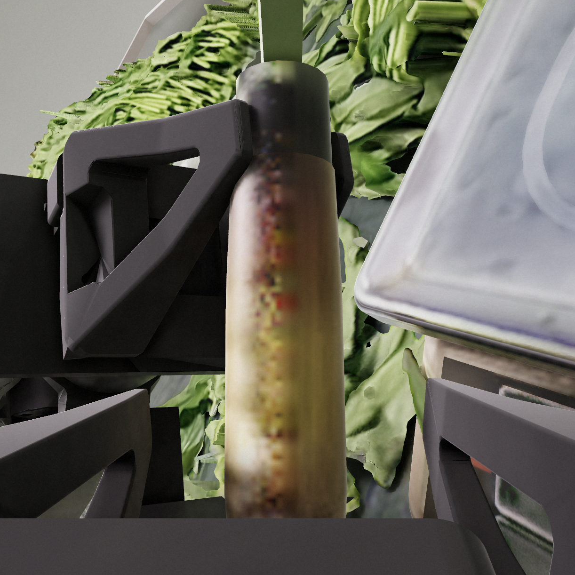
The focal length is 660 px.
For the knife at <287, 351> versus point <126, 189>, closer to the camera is the knife at <287, 351>.
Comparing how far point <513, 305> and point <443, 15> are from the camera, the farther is point <443, 15>.
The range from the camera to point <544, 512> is 27cm.
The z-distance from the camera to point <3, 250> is 20cm.
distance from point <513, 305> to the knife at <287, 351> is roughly 15cm
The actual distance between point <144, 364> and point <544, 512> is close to 17cm.
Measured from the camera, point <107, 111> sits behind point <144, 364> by 88cm.
